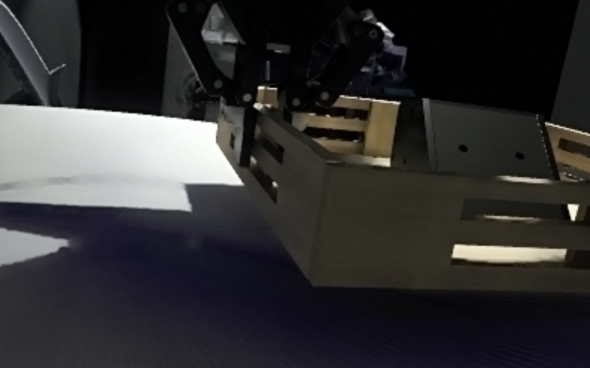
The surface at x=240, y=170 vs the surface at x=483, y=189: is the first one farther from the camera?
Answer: yes
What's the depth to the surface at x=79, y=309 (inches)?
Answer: ~10.3 inches
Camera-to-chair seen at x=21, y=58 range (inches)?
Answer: ~40.5 inches
